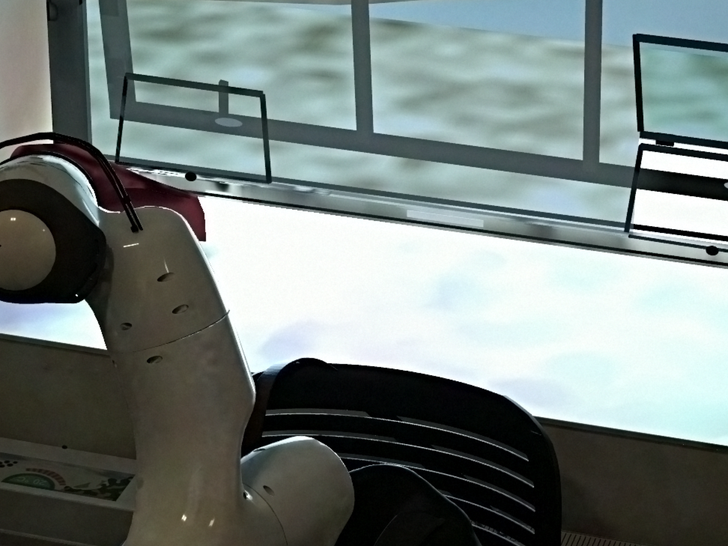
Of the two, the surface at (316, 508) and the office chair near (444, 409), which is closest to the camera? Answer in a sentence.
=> Out of the surface at (316, 508) and the office chair near (444, 409), closest to the camera is the surface at (316, 508).
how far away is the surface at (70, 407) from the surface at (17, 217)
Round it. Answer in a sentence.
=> A string stretched from the surface at (17, 217) to the surface at (70, 407) would measure 134 centimeters.
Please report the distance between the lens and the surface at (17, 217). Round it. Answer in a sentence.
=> Along the camera's viewing axis, the surface at (17, 217) is 208 centimeters out.
